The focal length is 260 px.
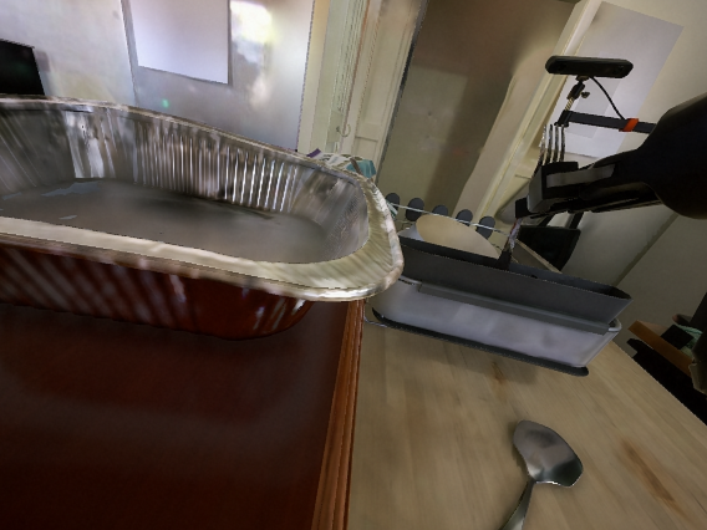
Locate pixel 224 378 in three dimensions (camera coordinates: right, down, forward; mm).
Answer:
(-58, 51, 111)

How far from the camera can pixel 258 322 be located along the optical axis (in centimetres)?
11.6

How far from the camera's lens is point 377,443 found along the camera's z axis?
0.848 feet

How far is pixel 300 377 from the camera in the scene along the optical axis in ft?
0.401

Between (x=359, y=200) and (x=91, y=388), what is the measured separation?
7.07 inches

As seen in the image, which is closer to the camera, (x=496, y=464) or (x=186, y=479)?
(x=186, y=479)

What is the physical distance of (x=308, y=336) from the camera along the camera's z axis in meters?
0.146

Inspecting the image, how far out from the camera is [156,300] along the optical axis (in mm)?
104

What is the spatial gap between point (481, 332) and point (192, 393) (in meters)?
0.339

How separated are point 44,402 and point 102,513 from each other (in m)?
0.048

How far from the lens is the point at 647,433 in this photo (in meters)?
0.361

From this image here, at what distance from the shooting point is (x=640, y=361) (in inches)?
26.09

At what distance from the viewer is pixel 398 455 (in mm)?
254

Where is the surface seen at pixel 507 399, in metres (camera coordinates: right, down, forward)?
(0.197, 0.175, 0.351)

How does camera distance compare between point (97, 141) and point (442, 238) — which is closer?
point (97, 141)

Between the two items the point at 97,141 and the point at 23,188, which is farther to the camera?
the point at 97,141

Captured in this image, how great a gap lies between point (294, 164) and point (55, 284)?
0.757 feet
